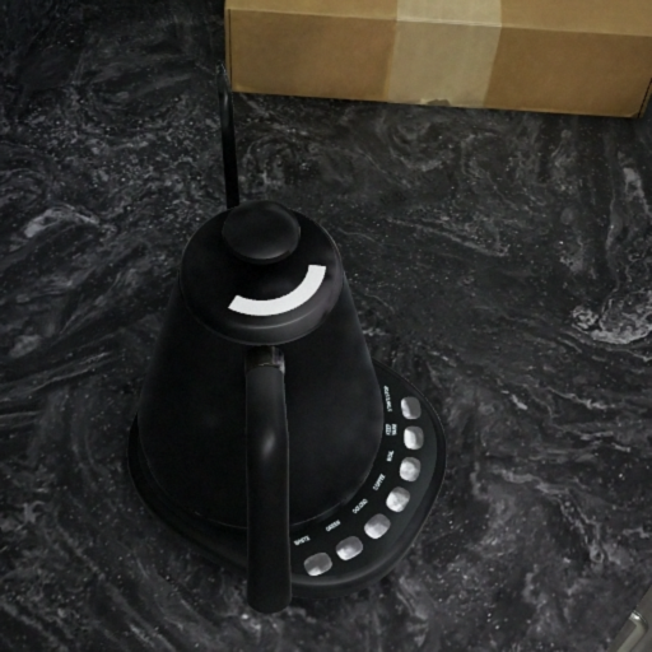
pixel x=140, y=484 distance to camera (mm):
688
pixel x=650, y=339 z-depth (mm):
794
the kettle lid @ x=296, y=273 camera range (mm):
568
depth reading for pixel x=543, y=498 (mm):
726
pixel x=299, y=642 z distance from camera (mm):
670
Distance (pixel x=70, y=133, the black electric kettle @ x=256, y=453) (mm):
419
farther item, the black electric kettle @ x=256, y=453 vs pixel x=389, y=411:
pixel x=389, y=411
